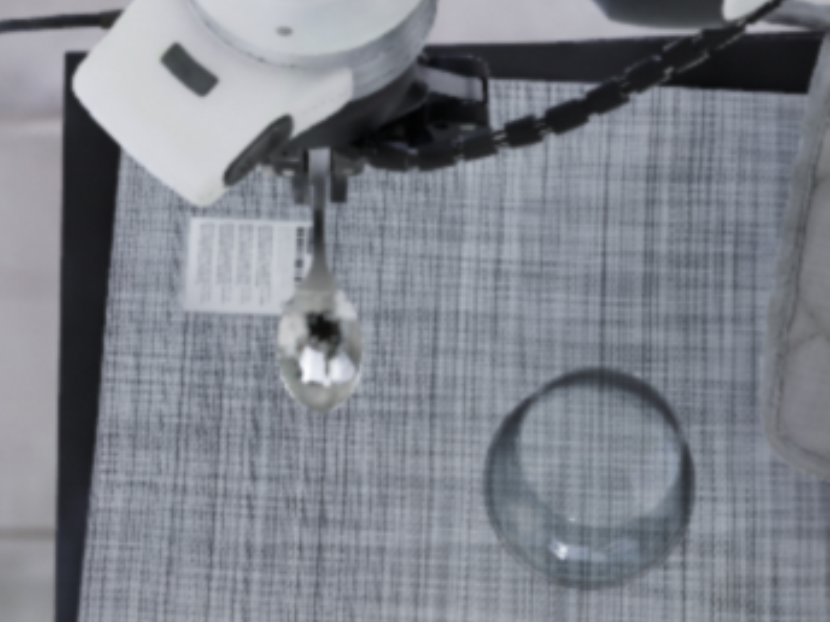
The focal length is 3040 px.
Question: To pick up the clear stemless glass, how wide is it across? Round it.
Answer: 9 cm.

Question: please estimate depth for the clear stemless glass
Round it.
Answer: 135 cm.

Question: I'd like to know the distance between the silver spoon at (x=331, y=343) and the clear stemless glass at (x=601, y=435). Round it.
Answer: 20 cm.

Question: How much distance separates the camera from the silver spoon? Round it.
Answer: 120 cm.

